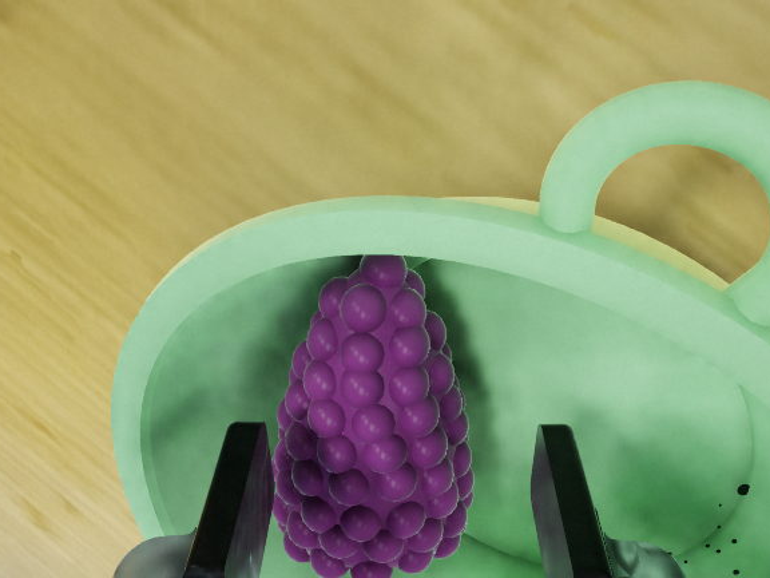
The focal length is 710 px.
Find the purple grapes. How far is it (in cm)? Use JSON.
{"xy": [364, 377], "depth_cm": 14.6}
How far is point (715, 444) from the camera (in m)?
0.154
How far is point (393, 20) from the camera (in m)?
0.141
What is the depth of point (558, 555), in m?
0.124
